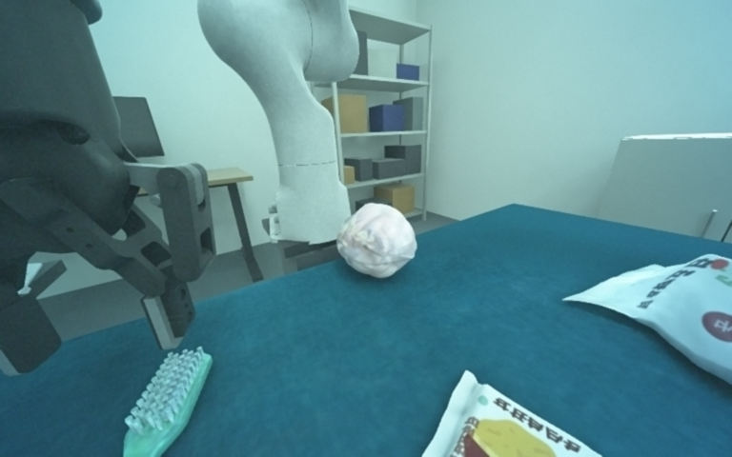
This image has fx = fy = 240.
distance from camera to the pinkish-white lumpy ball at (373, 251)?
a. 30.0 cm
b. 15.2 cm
a. 30.0 cm
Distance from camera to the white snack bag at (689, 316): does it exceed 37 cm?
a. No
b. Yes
a. No
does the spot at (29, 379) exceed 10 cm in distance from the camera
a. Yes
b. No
a. Yes
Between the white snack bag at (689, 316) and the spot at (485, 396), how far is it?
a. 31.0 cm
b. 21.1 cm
b. 21.1 cm
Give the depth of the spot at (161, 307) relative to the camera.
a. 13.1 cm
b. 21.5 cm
a. 13.1 cm
